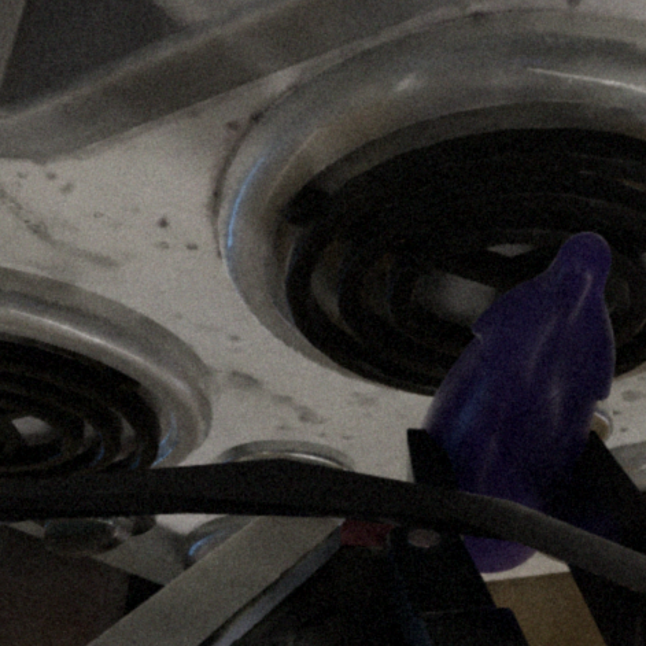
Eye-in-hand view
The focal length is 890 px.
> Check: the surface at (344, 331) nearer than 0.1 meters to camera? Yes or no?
No
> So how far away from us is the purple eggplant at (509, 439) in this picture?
142 millimeters, roughly.
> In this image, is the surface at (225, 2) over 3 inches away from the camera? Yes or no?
Yes
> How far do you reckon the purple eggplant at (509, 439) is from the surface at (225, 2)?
About 90 millimeters, straight-line.
